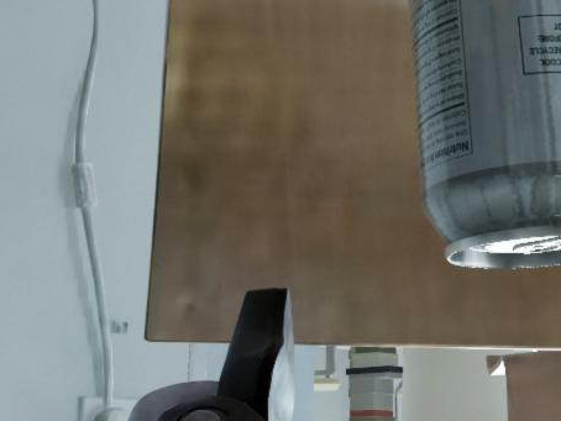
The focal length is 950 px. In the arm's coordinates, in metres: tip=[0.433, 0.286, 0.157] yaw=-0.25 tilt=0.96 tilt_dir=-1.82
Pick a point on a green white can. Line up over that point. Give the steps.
Green white can: pixel (541, 166)
Spot straight below the gripper: above the picture
Error right in the picture ≈ 0.016 m
Error up in the picture ≈ -0.065 m
Picture right, in the arm's axes = (cos(yaw), sin(yaw)) = (cos(-0.25), sin(-0.25)) = (0.969, -0.247)
Picture up, in the arm's axes = (-sin(yaw), cos(yaw)) = (0.247, 0.969)
Move = error right × picture right + error up × picture up = 0.016 × (0.969, -0.247) + (-0.065) × (0.247, 0.969) = (-0.001, -0.067) m
New position = tip + move = (0.433, 0.286) + (-0.001, -0.067) = (0.432, 0.219) m
Length of the move = √((-0.001)² + (-0.067)²) = 0.067 m
Lined up already (within 0.02 m)? 0.067 ≥ 0.02, so no
